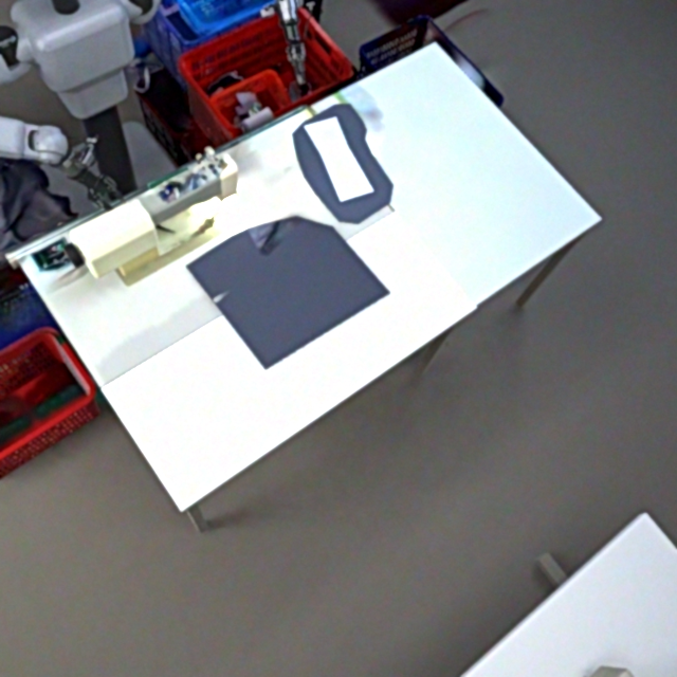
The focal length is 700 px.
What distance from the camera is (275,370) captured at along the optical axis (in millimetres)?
2117

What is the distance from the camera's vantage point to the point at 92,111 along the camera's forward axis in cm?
225.4

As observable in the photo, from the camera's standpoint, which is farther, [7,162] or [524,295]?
[524,295]

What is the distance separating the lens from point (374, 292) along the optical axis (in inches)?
88.41

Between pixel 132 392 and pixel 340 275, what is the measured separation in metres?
0.74

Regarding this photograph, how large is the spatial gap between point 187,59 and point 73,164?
0.96 m

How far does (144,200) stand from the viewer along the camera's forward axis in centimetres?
202.9

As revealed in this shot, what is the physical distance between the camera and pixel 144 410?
2.02 m

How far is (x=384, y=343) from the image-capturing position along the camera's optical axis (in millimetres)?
2193

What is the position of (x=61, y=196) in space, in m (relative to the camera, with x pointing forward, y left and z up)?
(2.385, 0.946, 0.487)

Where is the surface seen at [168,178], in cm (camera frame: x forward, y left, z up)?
(207.5, 50.5, 47.7)

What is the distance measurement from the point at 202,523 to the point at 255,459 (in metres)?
0.56

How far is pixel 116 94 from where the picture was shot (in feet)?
7.42

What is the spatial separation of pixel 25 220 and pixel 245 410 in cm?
102.5

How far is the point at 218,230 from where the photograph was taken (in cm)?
227.7

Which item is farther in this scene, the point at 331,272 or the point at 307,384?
the point at 331,272

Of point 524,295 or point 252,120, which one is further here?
point 524,295
